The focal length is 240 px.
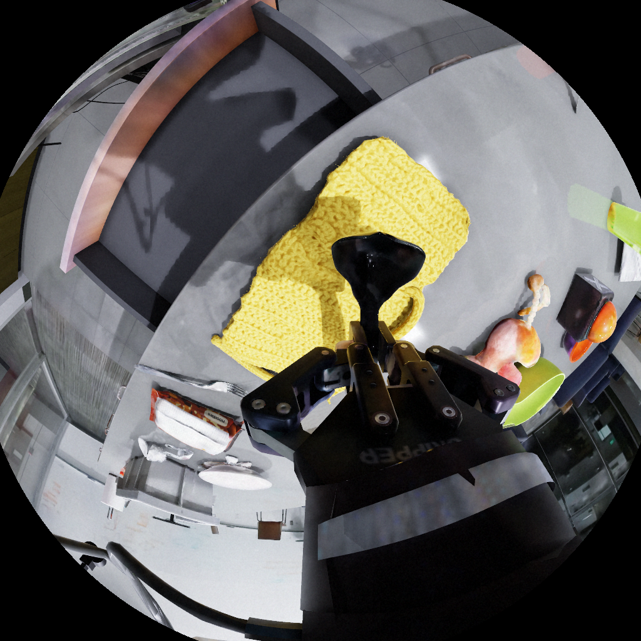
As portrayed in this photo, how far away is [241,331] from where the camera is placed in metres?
0.243

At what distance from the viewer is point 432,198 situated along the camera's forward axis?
0.568ft

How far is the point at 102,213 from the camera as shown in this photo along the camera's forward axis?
242mm

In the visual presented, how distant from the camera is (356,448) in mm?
68

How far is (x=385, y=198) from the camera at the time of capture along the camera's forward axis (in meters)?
0.176

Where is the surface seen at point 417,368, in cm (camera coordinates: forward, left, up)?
(9.8, -4.4, -2.1)

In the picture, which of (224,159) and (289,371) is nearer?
(289,371)

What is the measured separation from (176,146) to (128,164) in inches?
3.33

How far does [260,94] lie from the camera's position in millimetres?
203

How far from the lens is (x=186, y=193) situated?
27.3cm

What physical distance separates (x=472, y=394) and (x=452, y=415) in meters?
0.056

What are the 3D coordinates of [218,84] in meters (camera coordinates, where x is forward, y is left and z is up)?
(0.182, 0.138, 0.320)

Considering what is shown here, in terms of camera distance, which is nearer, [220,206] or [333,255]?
[333,255]

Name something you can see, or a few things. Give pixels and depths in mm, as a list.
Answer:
- animal toy (504, 335): 272 mm
- black box (585, 295): 227 mm
- black utensil (362, 266): 157 mm
- grey bin (142, 478): 427 mm
- white plate (247, 477): 586 mm

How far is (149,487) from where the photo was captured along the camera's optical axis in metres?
0.402

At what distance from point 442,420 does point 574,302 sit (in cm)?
47.7

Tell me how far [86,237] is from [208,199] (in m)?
0.234

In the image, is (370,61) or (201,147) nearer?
(201,147)
